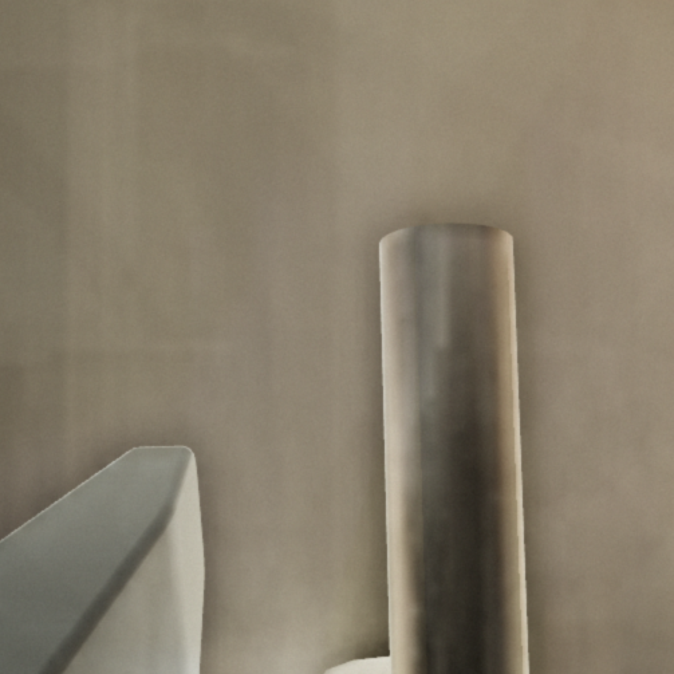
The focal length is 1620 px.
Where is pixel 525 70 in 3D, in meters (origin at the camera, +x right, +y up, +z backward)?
(0.018, 0.025, -0.155)

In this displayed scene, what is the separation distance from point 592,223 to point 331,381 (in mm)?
30

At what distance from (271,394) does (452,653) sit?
1.64 inches

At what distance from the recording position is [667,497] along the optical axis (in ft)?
0.490

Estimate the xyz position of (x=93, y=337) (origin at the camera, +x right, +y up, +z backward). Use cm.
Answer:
(-2.1, 0.0, -14.0)

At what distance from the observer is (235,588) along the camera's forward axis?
0.452ft

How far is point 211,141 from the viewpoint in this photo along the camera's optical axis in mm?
146

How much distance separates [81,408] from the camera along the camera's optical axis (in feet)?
0.453

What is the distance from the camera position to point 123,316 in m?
0.141

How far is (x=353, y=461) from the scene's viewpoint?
0.143 metres

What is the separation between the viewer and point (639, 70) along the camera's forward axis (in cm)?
15.8

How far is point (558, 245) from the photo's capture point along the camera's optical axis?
15.2cm

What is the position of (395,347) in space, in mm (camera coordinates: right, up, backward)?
(4, -1, -113)

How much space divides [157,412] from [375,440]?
1.9 cm

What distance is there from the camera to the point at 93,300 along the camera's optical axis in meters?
0.140

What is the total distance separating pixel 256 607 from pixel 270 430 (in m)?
0.015
